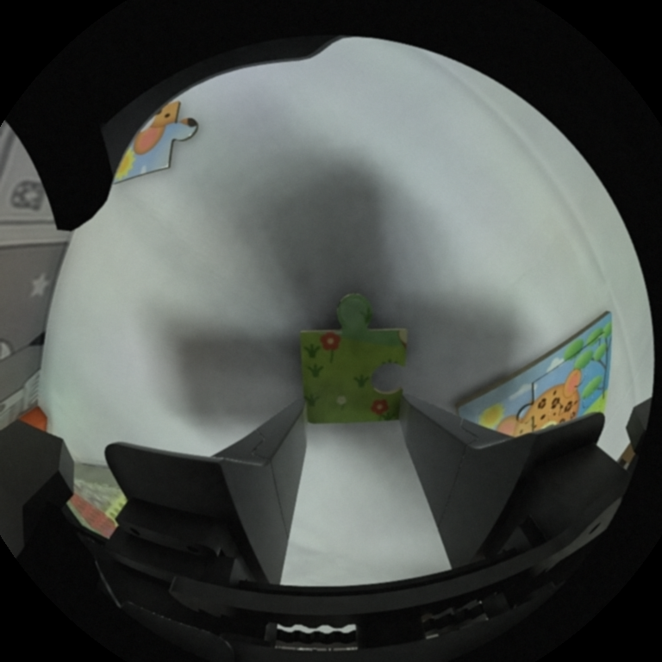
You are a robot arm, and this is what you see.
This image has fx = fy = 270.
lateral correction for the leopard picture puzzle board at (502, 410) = Right
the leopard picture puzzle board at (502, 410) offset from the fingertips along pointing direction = 0.015 meters
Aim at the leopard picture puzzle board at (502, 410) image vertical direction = Down
